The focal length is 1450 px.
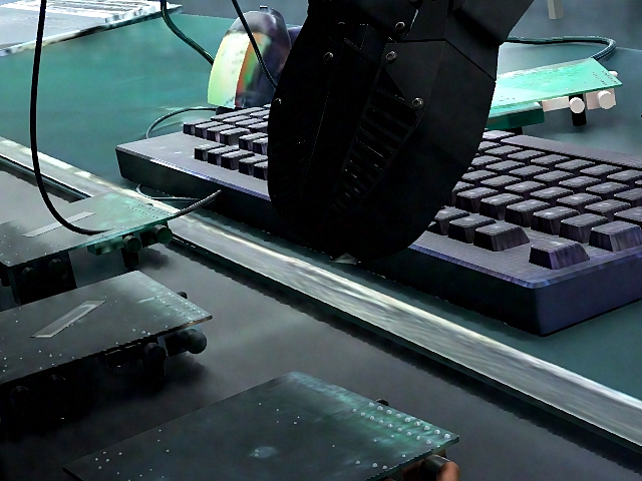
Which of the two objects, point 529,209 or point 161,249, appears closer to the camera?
point 529,209

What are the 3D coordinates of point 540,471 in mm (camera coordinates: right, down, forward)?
(68, 71, 449)

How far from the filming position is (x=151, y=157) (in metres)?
0.859

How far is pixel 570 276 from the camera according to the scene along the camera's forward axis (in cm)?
53.3

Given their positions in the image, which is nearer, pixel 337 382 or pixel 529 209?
pixel 337 382

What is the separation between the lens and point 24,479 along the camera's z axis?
514 millimetres

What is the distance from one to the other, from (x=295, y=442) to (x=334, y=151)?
0.090 m

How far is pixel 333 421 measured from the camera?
45.7 centimetres

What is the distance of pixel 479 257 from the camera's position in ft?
1.869

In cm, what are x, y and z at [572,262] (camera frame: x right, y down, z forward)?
(9.4, 0.8, 54.3)

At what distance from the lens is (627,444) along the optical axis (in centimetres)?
44.0

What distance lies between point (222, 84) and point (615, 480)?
62.1 cm

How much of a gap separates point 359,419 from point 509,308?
0.366 feet

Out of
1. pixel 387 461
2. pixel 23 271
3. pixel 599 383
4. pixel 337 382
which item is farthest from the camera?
pixel 23 271

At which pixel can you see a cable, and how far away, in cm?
(593,40), 107.4 cm

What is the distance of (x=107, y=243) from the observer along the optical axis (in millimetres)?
727

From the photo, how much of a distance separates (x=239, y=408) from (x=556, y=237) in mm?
167

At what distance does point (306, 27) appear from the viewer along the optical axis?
0.451 meters

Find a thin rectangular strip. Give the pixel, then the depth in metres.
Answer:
(76, 314), 0.606 metres
